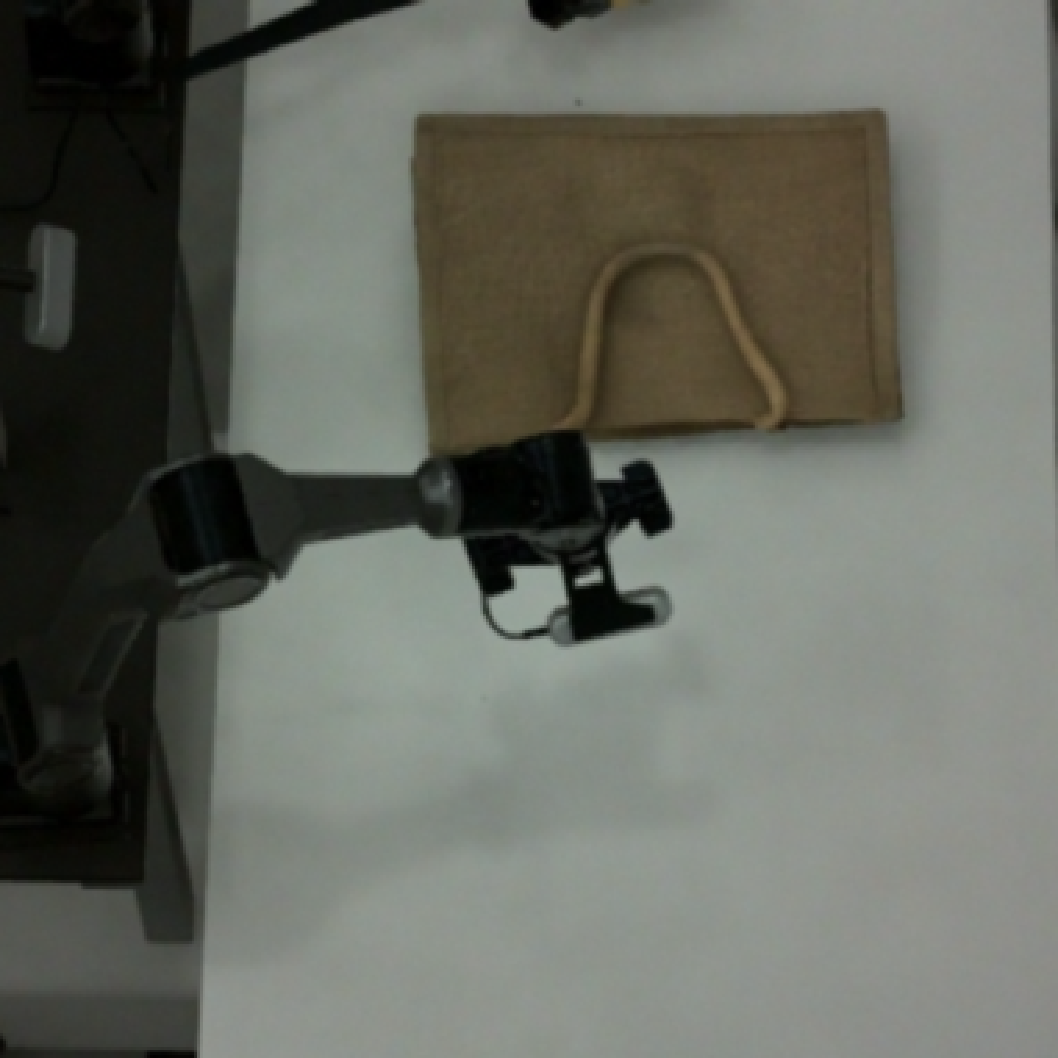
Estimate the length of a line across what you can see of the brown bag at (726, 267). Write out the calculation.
True size ≈ 36.8 cm
Edges: (419, 285), (894, 258)
Size in pixels = √((894 − 419)² + (285 − 258)²) = 476 px
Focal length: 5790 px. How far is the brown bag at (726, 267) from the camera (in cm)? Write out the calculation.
Distance = focal length × true size / size in pixels = 5790 × 36.8 / 476 = 447.6 cm
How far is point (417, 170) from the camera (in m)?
4.506
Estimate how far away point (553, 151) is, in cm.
451.7
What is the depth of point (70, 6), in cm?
434.4
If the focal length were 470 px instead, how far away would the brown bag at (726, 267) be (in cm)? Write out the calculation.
Distance = focal length × true size / size in pixels = 470 × 36.8 / 476 = 36.3 cm
